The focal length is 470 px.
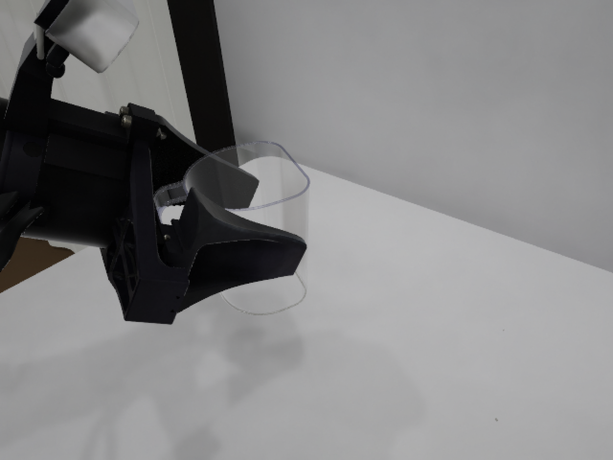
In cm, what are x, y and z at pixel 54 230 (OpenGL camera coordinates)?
(-10.7, 0.0, -19.9)

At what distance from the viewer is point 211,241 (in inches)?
7.72

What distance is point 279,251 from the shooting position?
9.25 inches

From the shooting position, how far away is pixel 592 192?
0.373 meters

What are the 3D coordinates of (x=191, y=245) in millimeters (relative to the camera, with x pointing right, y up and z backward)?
(-46, -6, -190)

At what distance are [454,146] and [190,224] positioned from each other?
309 millimetres

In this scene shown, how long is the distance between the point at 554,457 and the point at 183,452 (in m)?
0.212

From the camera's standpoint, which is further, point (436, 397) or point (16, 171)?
point (436, 397)

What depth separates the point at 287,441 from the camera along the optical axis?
28.2 centimetres

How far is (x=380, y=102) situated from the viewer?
1.509 feet

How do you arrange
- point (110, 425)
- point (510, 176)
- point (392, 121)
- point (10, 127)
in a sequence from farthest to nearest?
point (392, 121) > point (510, 176) > point (110, 425) > point (10, 127)

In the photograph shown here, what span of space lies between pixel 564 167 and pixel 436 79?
0.128m

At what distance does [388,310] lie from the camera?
364 mm

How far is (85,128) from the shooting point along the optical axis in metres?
0.195

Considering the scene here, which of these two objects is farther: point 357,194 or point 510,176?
point 357,194

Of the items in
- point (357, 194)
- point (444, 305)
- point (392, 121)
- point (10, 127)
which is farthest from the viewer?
point (357, 194)

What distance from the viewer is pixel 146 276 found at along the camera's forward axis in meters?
0.164

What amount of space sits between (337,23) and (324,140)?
127 mm

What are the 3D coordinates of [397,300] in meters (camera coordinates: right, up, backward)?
(0.072, -0.056, -0.373)

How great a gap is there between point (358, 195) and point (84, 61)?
1.197ft

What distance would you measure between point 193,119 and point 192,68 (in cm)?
7.6

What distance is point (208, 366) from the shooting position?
1.084 ft
